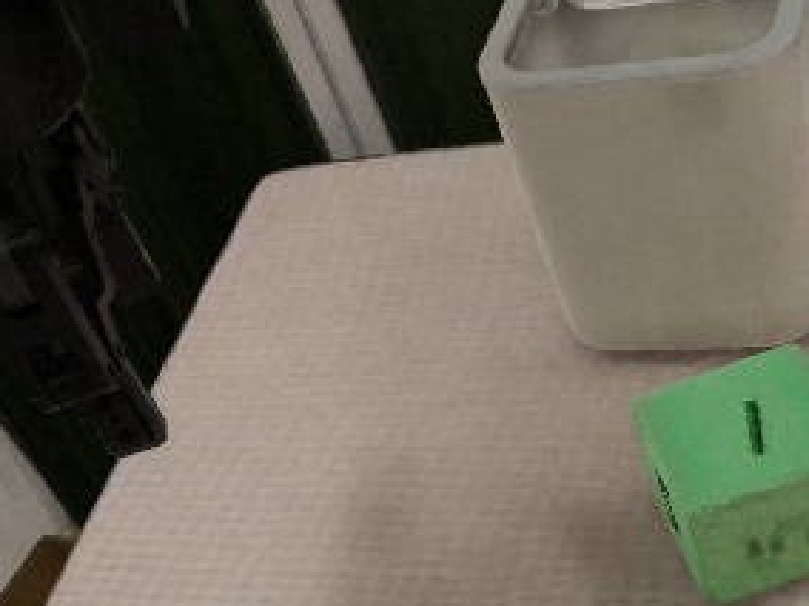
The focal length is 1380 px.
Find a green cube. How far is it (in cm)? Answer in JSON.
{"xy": [736, 473], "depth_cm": 54.1}
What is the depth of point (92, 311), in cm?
45.4
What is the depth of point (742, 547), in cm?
55.5
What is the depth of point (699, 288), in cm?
65.2
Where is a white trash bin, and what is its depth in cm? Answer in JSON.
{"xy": [670, 49], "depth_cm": 71.2}
